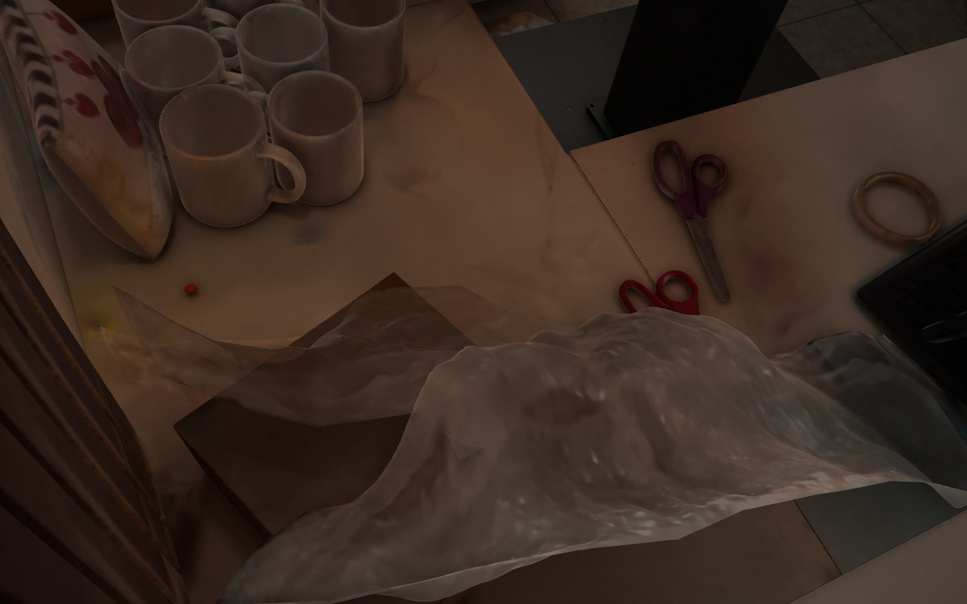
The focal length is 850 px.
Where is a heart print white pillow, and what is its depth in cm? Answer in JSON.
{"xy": [60, 63], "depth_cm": 63.8}
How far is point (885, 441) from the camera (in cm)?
67.6
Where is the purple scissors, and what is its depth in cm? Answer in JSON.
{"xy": [694, 198], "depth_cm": 82.3}
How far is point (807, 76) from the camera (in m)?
1.478
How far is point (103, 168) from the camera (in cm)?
63.8
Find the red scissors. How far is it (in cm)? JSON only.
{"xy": [689, 306], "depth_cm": 75.8}
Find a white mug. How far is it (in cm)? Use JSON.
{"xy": [209, 160], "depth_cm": 67.9}
